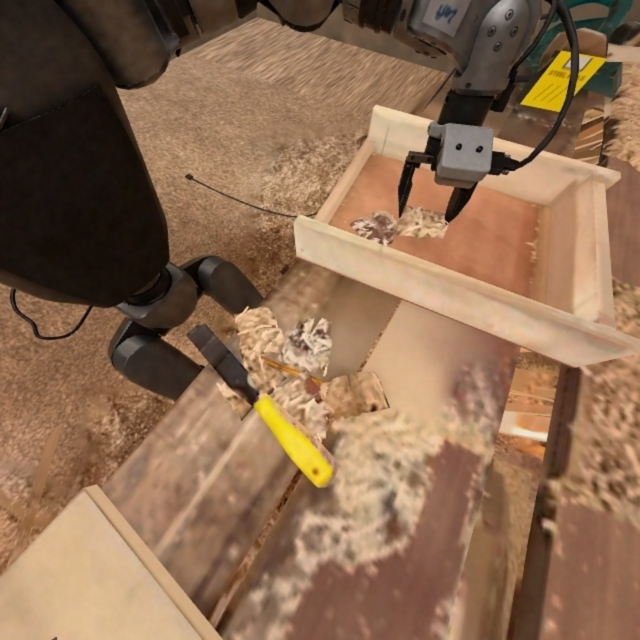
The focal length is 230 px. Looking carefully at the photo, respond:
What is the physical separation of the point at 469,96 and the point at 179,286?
1.679 ft

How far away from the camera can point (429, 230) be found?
0.344 metres

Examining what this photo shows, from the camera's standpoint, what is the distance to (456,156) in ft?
0.765

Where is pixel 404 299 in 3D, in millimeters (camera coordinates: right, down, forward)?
(136, -33, 376)

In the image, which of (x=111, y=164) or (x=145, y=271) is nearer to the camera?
(x=111, y=164)

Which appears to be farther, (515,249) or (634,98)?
(634,98)

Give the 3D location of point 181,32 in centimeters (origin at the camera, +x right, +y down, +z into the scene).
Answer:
(-12.8, -26.7, 21.7)

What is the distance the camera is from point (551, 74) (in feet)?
1.819

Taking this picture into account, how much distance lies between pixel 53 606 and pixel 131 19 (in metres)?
0.522

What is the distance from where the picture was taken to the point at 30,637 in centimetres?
20.5

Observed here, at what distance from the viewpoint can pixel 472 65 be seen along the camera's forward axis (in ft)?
0.731

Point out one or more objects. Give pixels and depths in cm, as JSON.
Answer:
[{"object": "yellow-handled chisel", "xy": [317, 466], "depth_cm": 25.4}]

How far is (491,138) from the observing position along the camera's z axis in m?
0.234

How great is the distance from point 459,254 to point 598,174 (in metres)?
0.266

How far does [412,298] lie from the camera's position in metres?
0.365

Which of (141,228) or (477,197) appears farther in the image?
(477,197)

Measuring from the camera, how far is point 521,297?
29.5cm

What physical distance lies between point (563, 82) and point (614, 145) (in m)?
0.192
